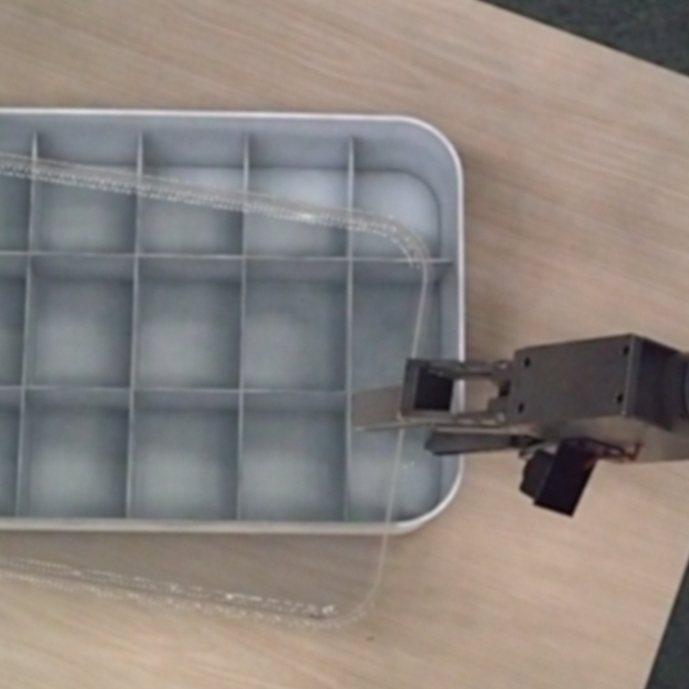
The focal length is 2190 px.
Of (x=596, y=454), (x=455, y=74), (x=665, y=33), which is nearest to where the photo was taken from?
(x=596, y=454)

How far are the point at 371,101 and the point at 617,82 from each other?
15.3cm

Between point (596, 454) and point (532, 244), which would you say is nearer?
point (596, 454)

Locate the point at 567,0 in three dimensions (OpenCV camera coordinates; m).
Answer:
(0.205, -0.315, 1.999)

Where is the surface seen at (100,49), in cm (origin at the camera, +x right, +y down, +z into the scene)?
(-15.0, -18.1, 134.1)

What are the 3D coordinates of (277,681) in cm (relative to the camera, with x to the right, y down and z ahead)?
(-3.8, 19.3, 125.6)

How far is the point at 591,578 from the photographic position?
127.4 centimetres

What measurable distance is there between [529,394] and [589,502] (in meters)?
0.242

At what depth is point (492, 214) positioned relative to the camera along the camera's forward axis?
132.4 centimetres

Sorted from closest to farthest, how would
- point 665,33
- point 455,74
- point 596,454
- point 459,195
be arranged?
point 596,454, point 459,195, point 455,74, point 665,33

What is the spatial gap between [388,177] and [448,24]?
108 millimetres

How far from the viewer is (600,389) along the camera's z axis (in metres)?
1.022

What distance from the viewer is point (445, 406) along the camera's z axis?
1119 millimetres

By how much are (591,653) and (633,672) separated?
26 millimetres

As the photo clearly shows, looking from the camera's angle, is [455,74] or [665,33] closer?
[455,74]

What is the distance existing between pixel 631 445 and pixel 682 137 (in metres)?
0.332

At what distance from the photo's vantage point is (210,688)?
1.254 metres

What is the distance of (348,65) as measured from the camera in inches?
52.87

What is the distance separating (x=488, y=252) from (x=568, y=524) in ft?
0.560

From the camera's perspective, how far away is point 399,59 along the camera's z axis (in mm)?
1345

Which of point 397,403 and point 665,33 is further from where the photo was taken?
point 665,33

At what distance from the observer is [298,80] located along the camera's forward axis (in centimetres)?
134.0

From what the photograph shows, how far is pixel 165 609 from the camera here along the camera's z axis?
126.4 centimetres
